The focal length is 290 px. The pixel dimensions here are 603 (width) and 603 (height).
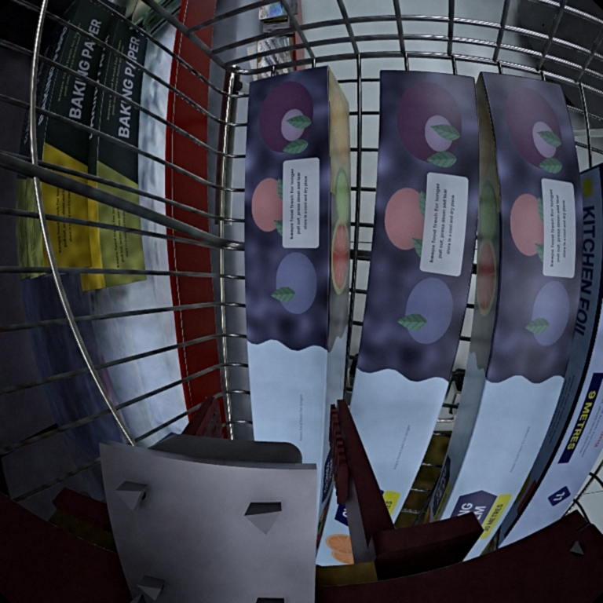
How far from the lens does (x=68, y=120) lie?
0.261 feet

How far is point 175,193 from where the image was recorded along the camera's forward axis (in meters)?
0.202

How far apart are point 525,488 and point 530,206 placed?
16.7 cm

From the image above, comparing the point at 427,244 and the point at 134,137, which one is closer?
the point at 427,244

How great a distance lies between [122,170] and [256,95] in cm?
17.7

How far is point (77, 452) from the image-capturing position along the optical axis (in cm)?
50.1

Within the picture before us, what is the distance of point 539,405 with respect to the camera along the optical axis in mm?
95

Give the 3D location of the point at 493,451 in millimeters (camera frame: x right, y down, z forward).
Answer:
(95, 74, 107)

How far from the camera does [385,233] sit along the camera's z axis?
11.1cm

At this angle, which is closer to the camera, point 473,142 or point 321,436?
point 473,142

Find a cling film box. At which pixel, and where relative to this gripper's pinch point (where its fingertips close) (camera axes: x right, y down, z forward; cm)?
[418, 115], offset (6.0, -13.1, -2.8)

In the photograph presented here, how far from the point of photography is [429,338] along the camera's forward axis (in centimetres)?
11.1

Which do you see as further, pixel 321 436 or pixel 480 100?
pixel 321 436

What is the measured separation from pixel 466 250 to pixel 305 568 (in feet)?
0.368

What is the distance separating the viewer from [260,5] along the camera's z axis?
3.76 inches

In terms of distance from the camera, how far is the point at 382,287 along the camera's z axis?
0.115 m

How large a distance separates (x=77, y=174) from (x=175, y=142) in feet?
0.406

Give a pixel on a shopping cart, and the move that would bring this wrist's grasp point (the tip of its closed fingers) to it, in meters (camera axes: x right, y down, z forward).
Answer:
(34, 168), offset (-0.095, -0.108, -0.052)

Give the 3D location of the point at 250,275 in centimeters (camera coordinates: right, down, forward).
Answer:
(-2.4, -1.2, 13.7)
